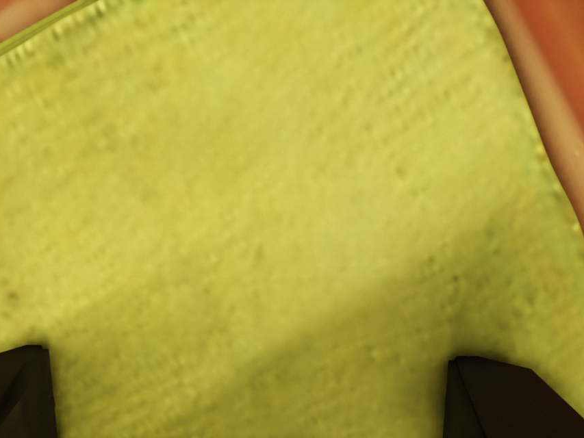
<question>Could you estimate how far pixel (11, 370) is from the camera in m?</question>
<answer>0.104 m</answer>
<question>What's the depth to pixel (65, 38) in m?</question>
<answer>0.101 m</answer>
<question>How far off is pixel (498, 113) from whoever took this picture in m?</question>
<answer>0.105 m</answer>
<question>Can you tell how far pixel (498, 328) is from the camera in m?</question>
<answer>0.112 m</answer>
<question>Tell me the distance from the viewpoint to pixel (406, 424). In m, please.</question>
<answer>0.116 m</answer>
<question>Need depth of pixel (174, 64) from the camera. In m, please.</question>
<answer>0.102 m</answer>
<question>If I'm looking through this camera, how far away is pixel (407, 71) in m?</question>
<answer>0.103 m</answer>
